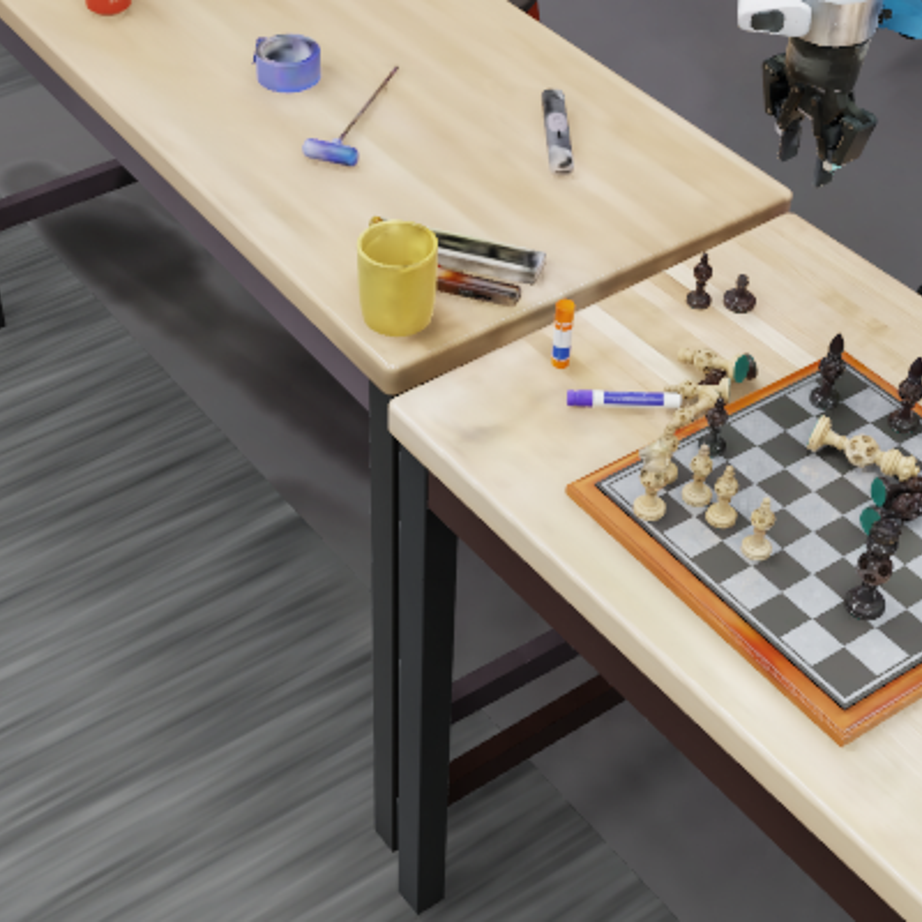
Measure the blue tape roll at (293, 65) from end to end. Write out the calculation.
Real size ≈ 9.2 cm
Edges: (251, 63), (319, 63)
Size in the image = 319 - 251 = 68 px
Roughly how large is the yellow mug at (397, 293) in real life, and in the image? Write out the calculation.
Real size ≈ 12.7 cm
Edges: (397, 219), (397, 335)
Size in the image = 335 - 219 = 116 px
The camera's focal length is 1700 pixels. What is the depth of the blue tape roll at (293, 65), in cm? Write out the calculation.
Depth = focal length · real size / size in the image = 1700 · 9.2 / 68 = 230.0 cm
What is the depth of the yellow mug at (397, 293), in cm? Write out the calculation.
Depth = focal length · real size / size in the image = 1700 · 12.7 / 116 = 186.1 cm
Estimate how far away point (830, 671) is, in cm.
149.1
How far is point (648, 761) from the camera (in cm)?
258.9
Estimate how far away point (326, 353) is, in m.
1.983
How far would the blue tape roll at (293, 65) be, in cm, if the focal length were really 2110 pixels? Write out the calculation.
Depth = focal length · real size / size in the image = 2110 · 9.2 / 68 = 285.5 cm
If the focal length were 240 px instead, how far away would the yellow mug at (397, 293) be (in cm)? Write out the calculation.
Depth = focal length · real size / size in the image = 240 · 12.7 / 116 = 26.3 cm
